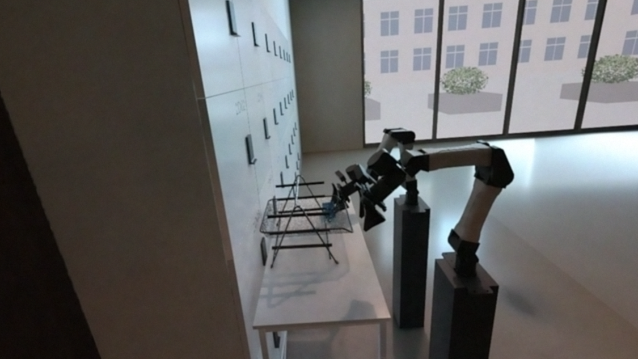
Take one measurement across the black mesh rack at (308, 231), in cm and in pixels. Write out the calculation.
Physical size ≈ 35.5 cm
Edge pixels: (261, 223), (349, 217)
Size in pixels = sqrt((349 - 261)^2 + (223 - 217)^2) = 88 px
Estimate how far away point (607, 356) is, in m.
1.324
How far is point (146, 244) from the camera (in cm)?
72.3
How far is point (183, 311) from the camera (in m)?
0.784
